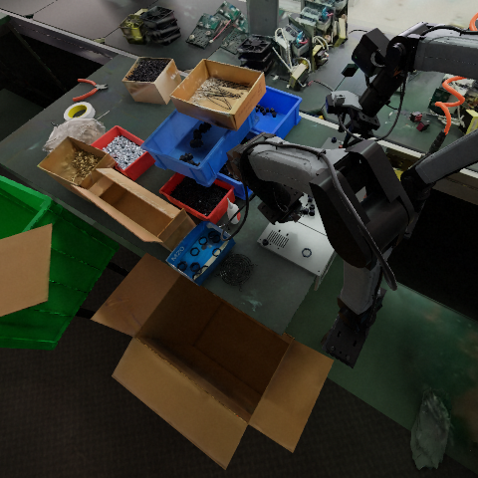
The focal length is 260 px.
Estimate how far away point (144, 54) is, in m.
1.208
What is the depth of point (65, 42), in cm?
141.6
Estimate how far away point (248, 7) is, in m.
1.021
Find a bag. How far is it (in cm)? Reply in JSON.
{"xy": [438, 403], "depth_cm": 115.3}
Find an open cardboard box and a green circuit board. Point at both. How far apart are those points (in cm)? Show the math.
Open cardboard box: at (182, 340), depth: about 122.2 cm
Green circuit board: at (210, 23), depth: about 119.7 cm
Difference in the image plane: about 148.8 cm
Depth difference = 122.2 - 119.7 = 2.5 cm
Distance = sqrt(difference in the image plane^2 + depth difference^2) = sqrt(148.8^2 + 2.5^2) = 148.8 cm
